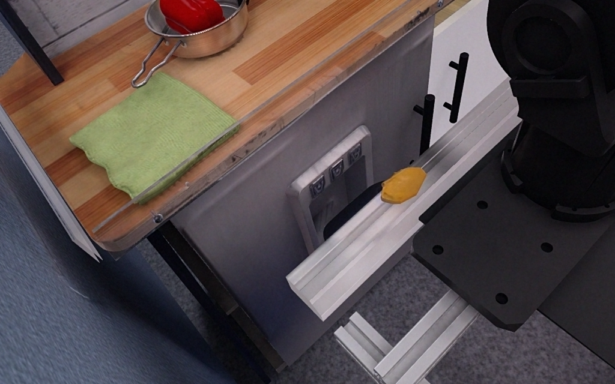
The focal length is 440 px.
**Question:** Note to self: check how much farther the point at (44, 113) is from the camera than the point at (432, 264). I need it in cm. No need to be exact. Just the number.
**Answer:** 16

**Question:** Is the silver metal pan at (240, 17) nearer the camera than the point at (609, 15), or is it the reverse?
**Answer:** point at (609, 15)

**Question:** Is the point at (340, 101) more in the foreground than the point at (529, 313)? True or false?
**Answer:** False.

**Question:** I want to know how far the point at (247, 35) is from the camera. I need it in cm. No need to be exact. Just the number.
**Answer:** 42

**Question:** Camera distance of the point at (132, 21), in cm? No need to be exact. Just the number.
**Answer:** 47

**Question:** what is distance between the silver metal pan at (240, 17) and the point at (247, 35)
I need it in cm. No need to be exact. Just the number.
**Answer:** 2

